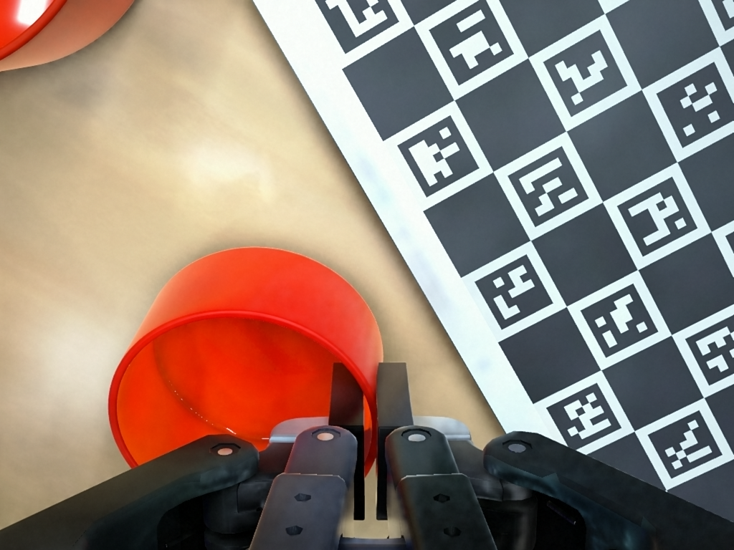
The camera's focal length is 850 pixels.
Query: Would you say pixel (x=443, y=29) lies more than 10cm from where the camera is?
Result: Yes
Query: What's the range from the camera to pixel (x=218, y=273)? (in cm)
Result: 19.6cm
Query: what depth is pixel (x=236, y=57) at
(in cm)
Result: 21.2cm
